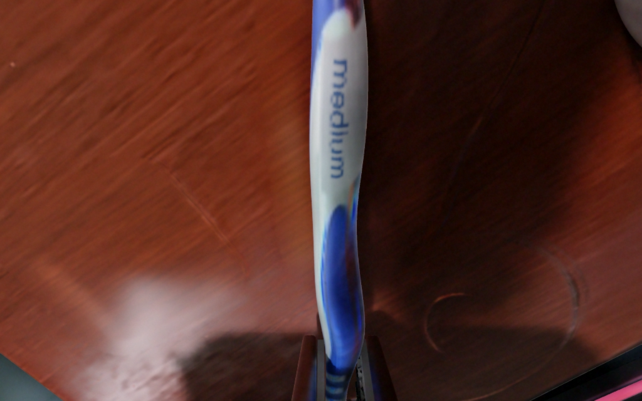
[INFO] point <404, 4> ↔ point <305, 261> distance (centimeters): 9.1
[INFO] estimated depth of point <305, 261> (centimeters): 23.3
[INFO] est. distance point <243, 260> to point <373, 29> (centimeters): 8.9
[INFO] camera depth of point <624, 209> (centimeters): 22.9
